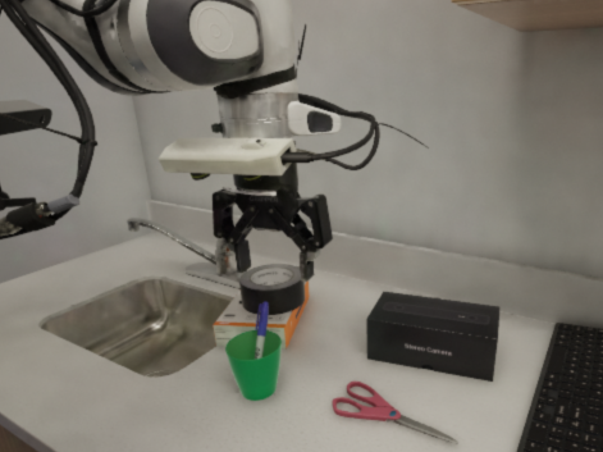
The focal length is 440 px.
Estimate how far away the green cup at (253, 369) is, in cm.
63.5
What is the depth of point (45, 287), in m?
0.993
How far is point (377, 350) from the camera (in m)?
0.709
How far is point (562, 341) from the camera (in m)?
0.742
